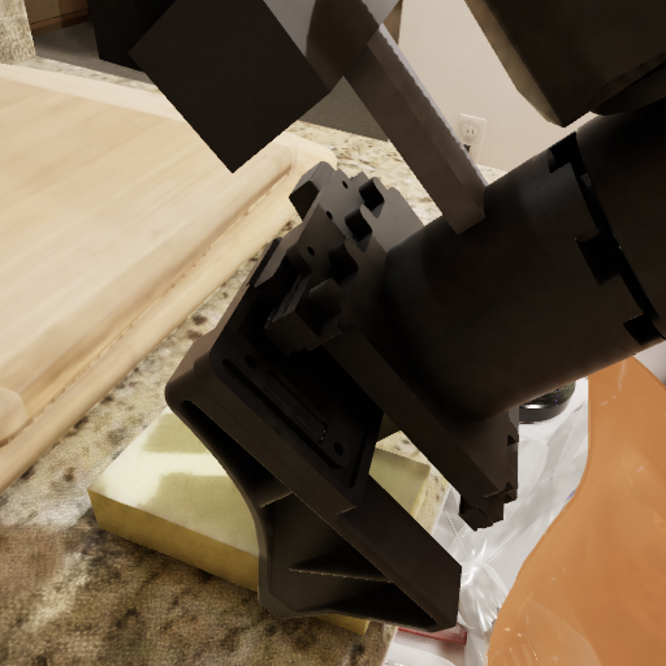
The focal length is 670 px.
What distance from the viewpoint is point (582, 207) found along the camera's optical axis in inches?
5.74

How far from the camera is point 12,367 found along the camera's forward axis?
0.941ft

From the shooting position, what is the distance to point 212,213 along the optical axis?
1.332 ft

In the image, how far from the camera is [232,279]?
415mm

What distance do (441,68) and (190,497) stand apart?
1.640 metres

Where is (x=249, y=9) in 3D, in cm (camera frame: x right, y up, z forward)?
(-1.2, 5.0, 11.6)

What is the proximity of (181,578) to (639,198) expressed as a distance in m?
0.201

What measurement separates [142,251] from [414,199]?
230mm

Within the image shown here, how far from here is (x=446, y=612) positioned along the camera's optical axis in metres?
0.172

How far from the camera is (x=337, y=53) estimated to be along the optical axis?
0.131m

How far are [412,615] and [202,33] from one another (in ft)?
0.492

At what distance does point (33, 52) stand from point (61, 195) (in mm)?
365

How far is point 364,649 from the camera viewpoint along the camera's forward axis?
0.227m

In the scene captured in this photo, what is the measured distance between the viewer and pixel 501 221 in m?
0.158

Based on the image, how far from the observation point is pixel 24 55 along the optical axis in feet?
2.268

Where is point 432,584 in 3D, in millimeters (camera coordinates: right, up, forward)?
(27, -69, 173)

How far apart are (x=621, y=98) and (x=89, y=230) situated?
1.008 feet

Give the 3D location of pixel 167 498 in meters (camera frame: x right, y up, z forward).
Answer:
(-0.060, -0.062, 0.246)
